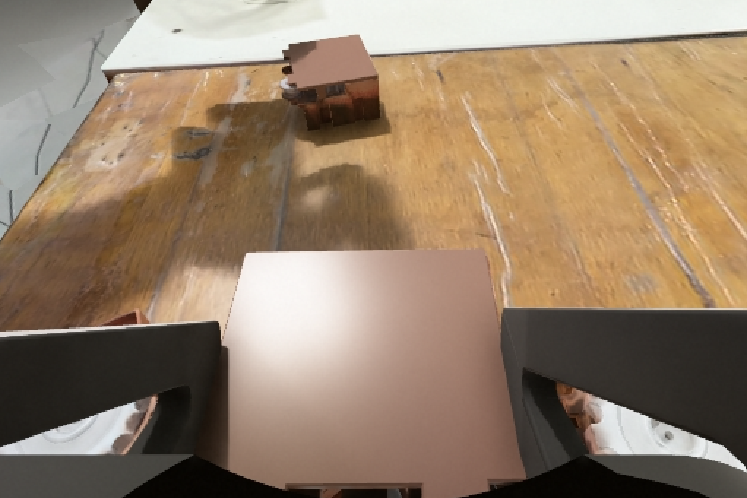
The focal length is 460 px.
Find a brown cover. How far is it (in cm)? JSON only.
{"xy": [379, 396], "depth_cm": 8.5}
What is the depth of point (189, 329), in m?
0.078
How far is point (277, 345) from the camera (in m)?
0.093
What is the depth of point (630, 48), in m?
0.348
